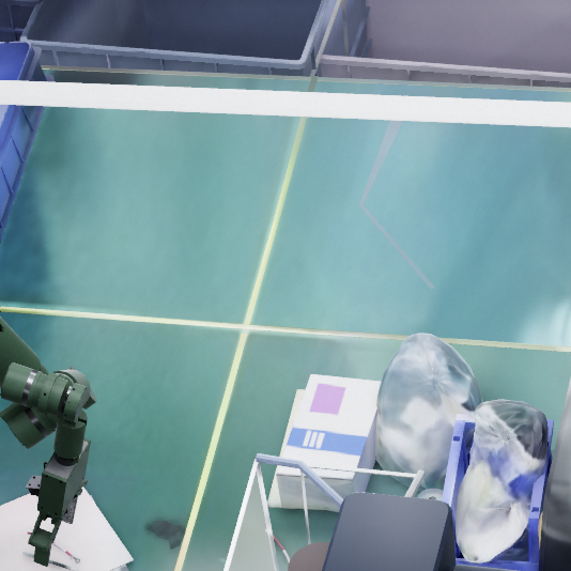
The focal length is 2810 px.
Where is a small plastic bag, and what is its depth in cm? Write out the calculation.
Pixel: (507, 457)
Endpoints: (503, 508), (513, 401)
Size in pixels = sqrt((513 - 503)^2 + (508 - 401)^2) = 107 px
Real size ≈ 17.0 cm
Depth = focal length * real size / size in pixels = 2810 * 17.0 / 107 = 446.4 cm
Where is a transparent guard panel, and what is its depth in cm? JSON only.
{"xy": [251, 558], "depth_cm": 382.7}
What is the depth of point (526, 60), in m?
5.882
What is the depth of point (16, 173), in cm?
508.6
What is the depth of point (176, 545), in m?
4.460
